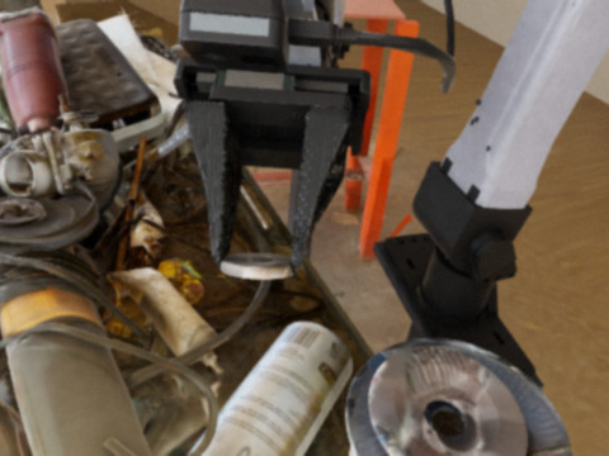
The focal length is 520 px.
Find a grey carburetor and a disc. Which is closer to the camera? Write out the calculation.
Grey carburetor: at (38, 177), depth ≈ 46.6 cm
Disc: at (490, 423), depth ≈ 26.3 cm
Compare the depths: 26.3 < 46.6
Answer: disc
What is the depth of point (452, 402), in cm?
27.6
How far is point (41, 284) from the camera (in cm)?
37.5
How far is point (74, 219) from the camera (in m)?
0.447
